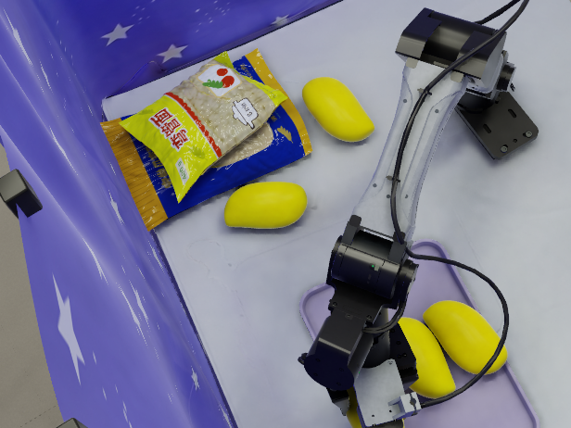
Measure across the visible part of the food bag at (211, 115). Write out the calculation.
Real span ≈ 17.6 cm
Opposite edges: (157, 156), (256, 81)
Apparent span = √((256 - 157)² + (156 - 81)²) = 124 px
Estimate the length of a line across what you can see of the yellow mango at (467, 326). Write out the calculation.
Real span ≈ 6.2 cm
Opposite edges: (445, 349), (480, 314)
Apparent span = √((480 - 445)² + (349 - 314)²) = 49 px
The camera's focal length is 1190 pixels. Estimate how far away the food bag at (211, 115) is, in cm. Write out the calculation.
Depth = focal length × real span / apparent span = 1190 × 17.6 / 124 = 168.9 cm
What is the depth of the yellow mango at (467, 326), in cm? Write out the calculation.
Depth = focal length × real span / apparent span = 1190 × 6.2 / 49 = 150.6 cm
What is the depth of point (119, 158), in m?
1.683
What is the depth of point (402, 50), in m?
1.213
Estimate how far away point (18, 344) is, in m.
2.443
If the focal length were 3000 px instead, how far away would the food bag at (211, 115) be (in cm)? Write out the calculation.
Depth = focal length × real span / apparent span = 3000 × 17.6 / 124 = 425.8 cm
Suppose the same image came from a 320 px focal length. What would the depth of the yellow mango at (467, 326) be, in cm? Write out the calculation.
Depth = focal length × real span / apparent span = 320 × 6.2 / 49 = 40.5 cm
